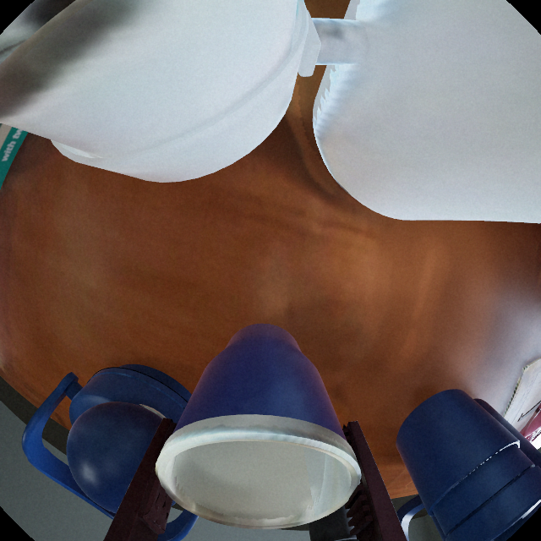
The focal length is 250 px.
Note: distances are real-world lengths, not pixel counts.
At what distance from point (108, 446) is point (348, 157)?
0.615 feet

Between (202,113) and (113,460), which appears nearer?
(202,113)

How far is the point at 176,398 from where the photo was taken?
6.21 inches

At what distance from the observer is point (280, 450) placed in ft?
0.343

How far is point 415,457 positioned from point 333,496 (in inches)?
3.97

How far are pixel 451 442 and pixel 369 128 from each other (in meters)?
0.176

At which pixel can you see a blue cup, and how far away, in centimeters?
(244, 414), 5.8 centimeters

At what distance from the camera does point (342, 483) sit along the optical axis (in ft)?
0.207

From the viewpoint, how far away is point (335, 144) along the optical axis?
0.358 feet

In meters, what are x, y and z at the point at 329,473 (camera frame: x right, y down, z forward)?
(0.024, 0.082, 0.074)

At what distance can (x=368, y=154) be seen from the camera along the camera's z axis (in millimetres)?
86

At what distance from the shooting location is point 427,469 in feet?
0.321

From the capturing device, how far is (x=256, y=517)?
0.066 metres

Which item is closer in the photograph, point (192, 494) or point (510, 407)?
point (192, 494)

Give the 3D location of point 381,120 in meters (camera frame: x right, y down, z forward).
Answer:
(0.035, -0.048, 0.063)

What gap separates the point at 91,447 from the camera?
0.080 meters

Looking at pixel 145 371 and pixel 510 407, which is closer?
pixel 145 371

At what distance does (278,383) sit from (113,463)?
0.331 ft
